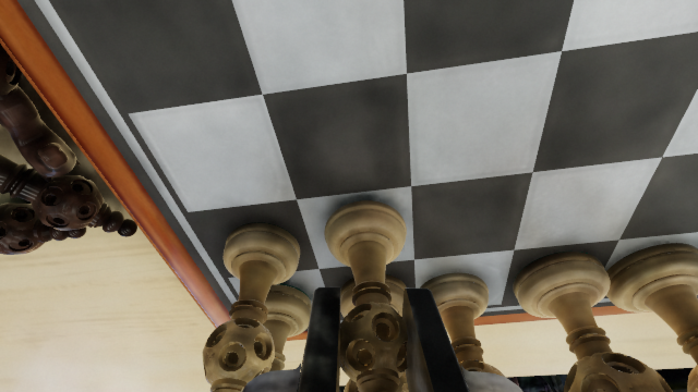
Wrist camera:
### What is the distance between the camera and the spot at [21, 219]?
A) 5.5 in
B) 3.1 in
A) 5.5 in

### Depth to the spot at [464, 281], please.
A) 5.9 in
B) 2.8 in
C) 4.1 in
D) 1.9 in
A) 5.9 in

### The spot at [573, 47]: more than 1 in from the lens or not?
A) No
B) Yes
B) Yes

### Please estimate how far the spot at [649, 296] lies from the spot at [573, 47].
A) 6.4 in
B) 4.4 in
B) 4.4 in

### Camera distance of the spot at [104, 235]?
A) 13.9 in
B) 6.5 in
C) 29.6 in
B) 6.5 in

